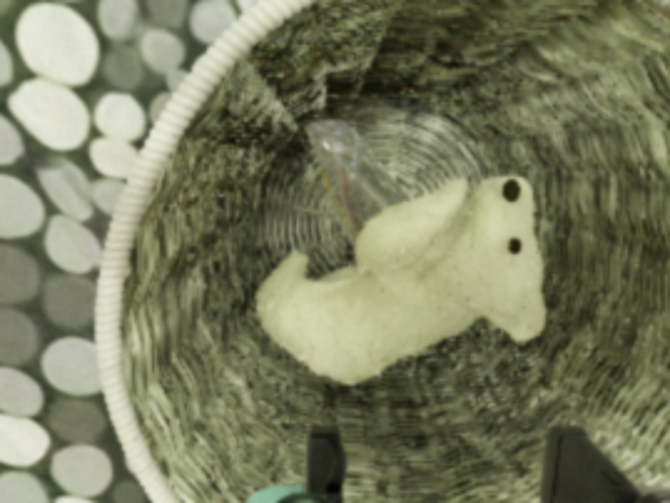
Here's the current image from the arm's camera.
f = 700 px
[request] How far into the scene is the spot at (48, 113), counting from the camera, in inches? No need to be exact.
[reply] 18
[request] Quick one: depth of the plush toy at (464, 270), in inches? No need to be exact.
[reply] 15
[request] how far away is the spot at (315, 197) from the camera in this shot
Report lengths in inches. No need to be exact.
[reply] 20
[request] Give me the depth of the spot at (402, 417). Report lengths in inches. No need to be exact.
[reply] 18
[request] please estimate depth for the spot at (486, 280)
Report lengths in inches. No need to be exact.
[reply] 15
